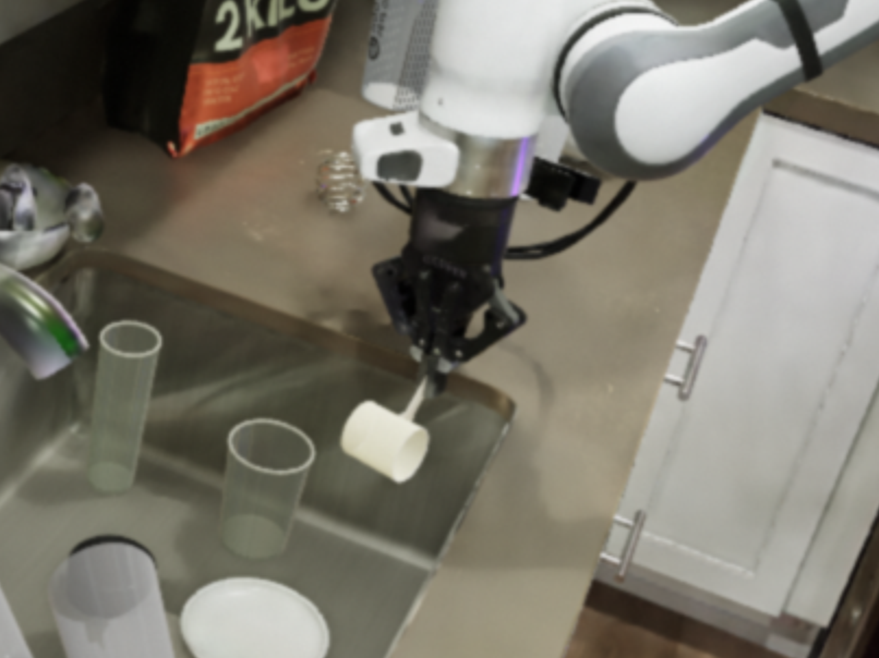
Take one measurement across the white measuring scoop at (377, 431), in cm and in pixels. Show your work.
Actual size ≈ 6.4 cm
Edges: (342, 433), (425, 429)
Apparent size = √((425 − 342)² + (433 − 429)²) = 83 px
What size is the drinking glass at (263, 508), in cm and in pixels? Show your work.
Actual size ≈ 11.7 cm
Edges: (257, 562), (274, 420)
Apparent size = √((274 − 257)² + (562 − 420)²) = 143 px
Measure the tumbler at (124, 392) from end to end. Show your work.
Actual size ≈ 15.0 cm
Edges: (113, 494), (132, 322)
Apparent size = √((132 − 113)² + (494 − 322)²) = 173 px
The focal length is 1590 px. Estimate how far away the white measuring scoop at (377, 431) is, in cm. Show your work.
Depth = focal length × actual size ÷ apparent size = 1590 × 6.4 ÷ 83 = 122.6 cm
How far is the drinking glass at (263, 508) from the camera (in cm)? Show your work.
Depth = focal length × actual size ÷ apparent size = 1590 × 11.7 ÷ 143 = 130.1 cm
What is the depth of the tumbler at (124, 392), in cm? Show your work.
Depth = focal length × actual size ÷ apparent size = 1590 × 15.0 ÷ 173 = 137.9 cm
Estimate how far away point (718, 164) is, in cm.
176.7
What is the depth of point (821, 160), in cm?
207.7
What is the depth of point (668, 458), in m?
2.333
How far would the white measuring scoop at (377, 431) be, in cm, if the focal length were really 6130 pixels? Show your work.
Depth = focal length × actual size ÷ apparent size = 6130 × 6.4 ÷ 83 = 472.7 cm
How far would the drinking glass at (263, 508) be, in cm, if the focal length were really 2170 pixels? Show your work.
Depth = focal length × actual size ÷ apparent size = 2170 × 11.7 ÷ 143 = 177.5 cm
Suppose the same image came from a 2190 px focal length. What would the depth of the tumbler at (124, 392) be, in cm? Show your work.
Depth = focal length × actual size ÷ apparent size = 2190 × 15.0 ÷ 173 = 189.9 cm
